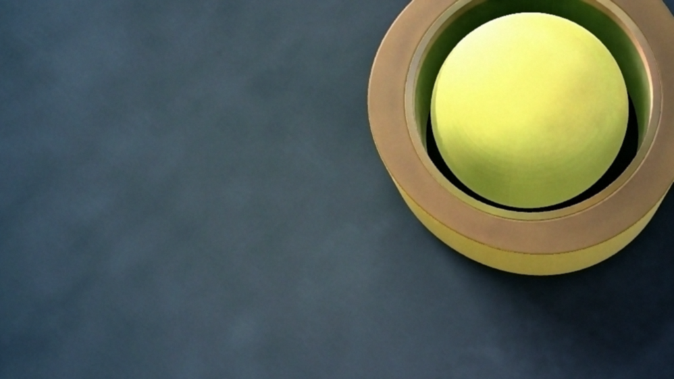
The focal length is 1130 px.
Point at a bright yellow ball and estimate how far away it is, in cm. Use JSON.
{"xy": [532, 99], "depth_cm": 34.6}
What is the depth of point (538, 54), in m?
0.350
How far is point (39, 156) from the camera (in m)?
0.440
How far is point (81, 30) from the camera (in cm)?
44.8
